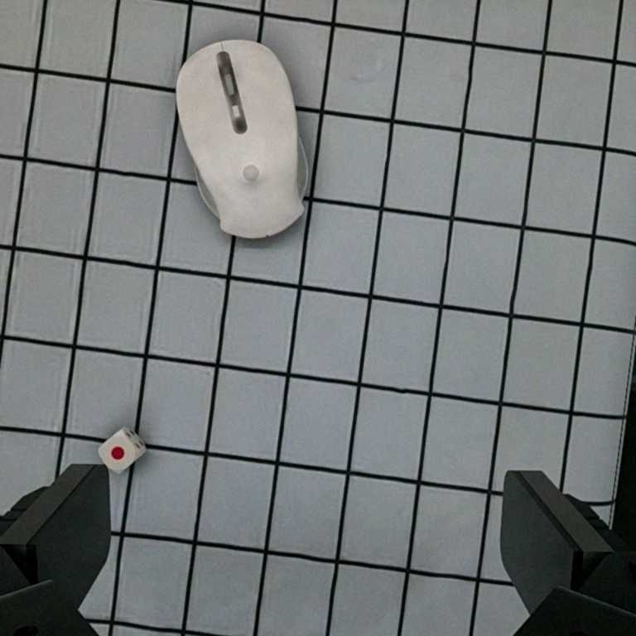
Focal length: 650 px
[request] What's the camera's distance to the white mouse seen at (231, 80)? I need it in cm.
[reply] about 31.7 cm
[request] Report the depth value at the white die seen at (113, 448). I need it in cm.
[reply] about 32.8 cm
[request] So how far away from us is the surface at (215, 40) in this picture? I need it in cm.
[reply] about 34.8 cm
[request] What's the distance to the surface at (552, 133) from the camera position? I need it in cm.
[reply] about 34.9 cm
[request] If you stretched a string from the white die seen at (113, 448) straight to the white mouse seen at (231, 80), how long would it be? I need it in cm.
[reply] about 19.1 cm
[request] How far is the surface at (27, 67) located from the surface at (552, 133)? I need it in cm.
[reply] about 28.1 cm
